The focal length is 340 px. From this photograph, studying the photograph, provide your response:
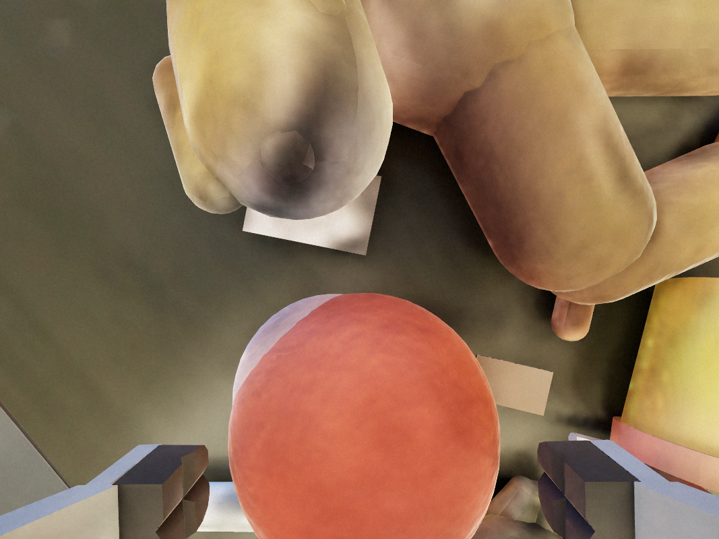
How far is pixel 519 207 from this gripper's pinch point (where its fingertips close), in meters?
0.078

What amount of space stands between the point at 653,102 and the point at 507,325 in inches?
3.96

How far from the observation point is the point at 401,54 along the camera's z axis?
0.087 metres

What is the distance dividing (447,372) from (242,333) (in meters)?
0.092

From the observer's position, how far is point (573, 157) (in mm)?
85

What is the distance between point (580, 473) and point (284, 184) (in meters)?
0.079

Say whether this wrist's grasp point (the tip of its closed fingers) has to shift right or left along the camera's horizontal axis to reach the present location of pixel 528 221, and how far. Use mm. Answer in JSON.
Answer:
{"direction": "right", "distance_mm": 44}

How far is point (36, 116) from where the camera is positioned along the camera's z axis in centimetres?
14.0

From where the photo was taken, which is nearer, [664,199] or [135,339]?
[664,199]

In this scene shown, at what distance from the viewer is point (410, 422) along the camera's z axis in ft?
0.216

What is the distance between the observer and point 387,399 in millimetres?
67

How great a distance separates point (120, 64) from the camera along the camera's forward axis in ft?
0.453

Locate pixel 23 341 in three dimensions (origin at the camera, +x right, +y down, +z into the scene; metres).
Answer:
(-0.141, 0.030, 0.142)

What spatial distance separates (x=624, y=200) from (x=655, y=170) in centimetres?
3.6

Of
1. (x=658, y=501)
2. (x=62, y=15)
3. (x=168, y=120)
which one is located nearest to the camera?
(x=658, y=501)

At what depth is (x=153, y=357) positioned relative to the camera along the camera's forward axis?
0.140 meters

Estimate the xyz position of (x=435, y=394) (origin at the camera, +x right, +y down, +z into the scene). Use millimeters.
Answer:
(16, 26, 70)

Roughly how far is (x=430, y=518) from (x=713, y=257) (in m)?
0.114

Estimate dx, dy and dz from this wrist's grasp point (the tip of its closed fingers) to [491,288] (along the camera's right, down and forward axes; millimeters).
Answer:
(49, -40, 52)

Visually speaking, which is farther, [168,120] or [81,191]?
[81,191]

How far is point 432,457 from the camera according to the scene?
0.214 ft

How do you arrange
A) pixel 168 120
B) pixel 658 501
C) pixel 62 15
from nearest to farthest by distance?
pixel 658 501 → pixel 168 120 → pixel 62 15

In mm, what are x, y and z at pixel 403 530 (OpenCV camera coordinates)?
(8, 49, 63)

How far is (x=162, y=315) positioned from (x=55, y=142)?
0.276 ft

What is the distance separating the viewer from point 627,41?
0.307 ft

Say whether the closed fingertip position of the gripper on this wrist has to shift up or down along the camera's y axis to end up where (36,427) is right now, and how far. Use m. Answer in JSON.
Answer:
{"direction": "down", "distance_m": 0.019}
